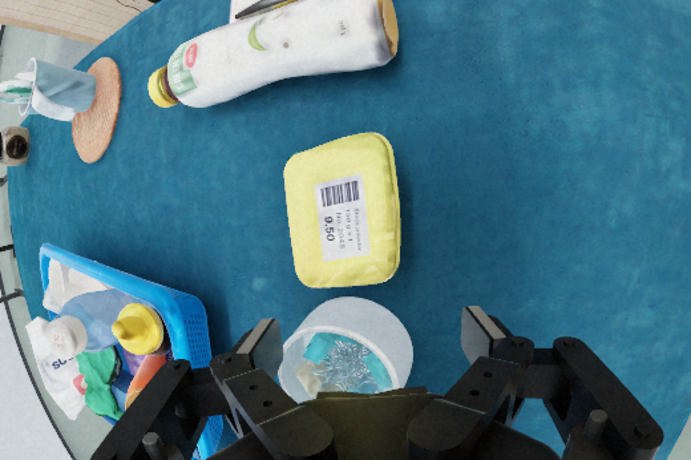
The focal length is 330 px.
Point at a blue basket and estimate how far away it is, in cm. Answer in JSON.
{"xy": [172, 305], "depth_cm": 24.3}
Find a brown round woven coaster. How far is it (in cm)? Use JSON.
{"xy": [88, 136], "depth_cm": 33.4}
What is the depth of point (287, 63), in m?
0.200
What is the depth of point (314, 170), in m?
0.200
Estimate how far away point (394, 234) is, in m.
0.193
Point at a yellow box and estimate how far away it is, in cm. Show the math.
Position in the image: (330, 180)
Endpoints: (335, 139), (352, 285)
Size in pixels = sqrt((352 - 335)^2 + (285 - 139)^2) = 147 px
True size ≈ 9.3 cm
Depth = focal length * true size / size in pixels = 330 * 9.3 / 147 = 20.9 cm
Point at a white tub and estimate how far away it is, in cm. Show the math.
Position in the image: (350, 309)
Endpoints: (315, 309), (413, 357)
Size in pixels = sqrt((413 - 315)^2 + (357 - 309)^2) = 109 px
True size ≈ 9.1 cm
Depth = focal length * true size / size in pixels = 330 * 9.1 / 109 = 27.6 cm
